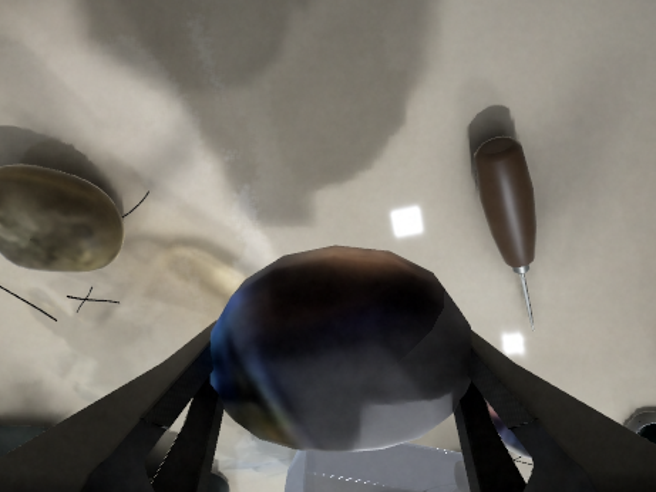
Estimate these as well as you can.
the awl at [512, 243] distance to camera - 0.188 meters
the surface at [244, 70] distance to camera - 0.167 meters
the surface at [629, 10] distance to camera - 0.147 meters
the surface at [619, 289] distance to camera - 0.228 meters
